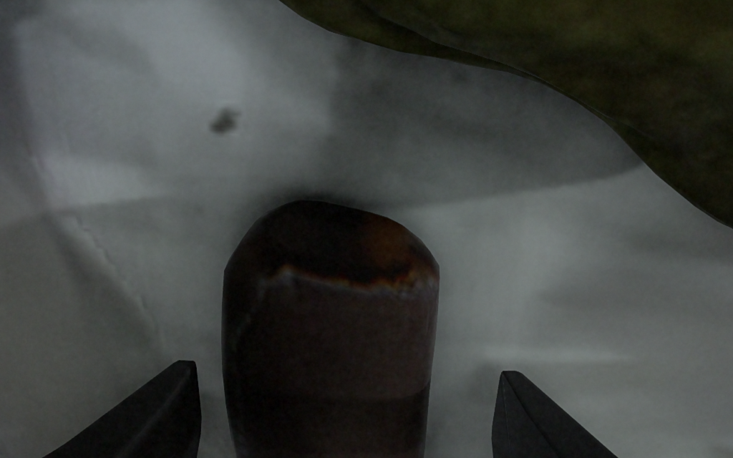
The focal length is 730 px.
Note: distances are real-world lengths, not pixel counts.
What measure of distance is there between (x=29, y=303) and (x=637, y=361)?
0.351 feet

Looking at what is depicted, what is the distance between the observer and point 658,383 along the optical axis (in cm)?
12.1

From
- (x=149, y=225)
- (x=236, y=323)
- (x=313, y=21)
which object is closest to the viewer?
(x=313, y=21)

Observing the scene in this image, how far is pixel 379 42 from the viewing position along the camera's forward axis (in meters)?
0.075

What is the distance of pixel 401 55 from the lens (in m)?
0.101

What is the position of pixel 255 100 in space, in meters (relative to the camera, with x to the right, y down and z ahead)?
(-0.016, -0.019, 0.107)

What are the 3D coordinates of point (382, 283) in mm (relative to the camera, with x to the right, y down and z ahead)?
(2, 7, 94)

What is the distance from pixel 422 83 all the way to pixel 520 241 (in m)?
0.029

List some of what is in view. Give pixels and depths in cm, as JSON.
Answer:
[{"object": "dark brown block", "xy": [313, 274], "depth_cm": 9.4}]

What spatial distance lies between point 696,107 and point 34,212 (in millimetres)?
104

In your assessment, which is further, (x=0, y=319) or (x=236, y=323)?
(x=0, y=319)

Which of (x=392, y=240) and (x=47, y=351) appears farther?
(x=47, y=351)

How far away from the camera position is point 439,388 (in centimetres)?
12.8

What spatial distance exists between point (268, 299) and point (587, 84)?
0.049m

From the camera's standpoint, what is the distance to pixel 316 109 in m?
0.106

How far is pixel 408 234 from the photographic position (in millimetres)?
103

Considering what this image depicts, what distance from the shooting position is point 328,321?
0.310 ft

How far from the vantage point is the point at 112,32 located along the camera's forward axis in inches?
4.15
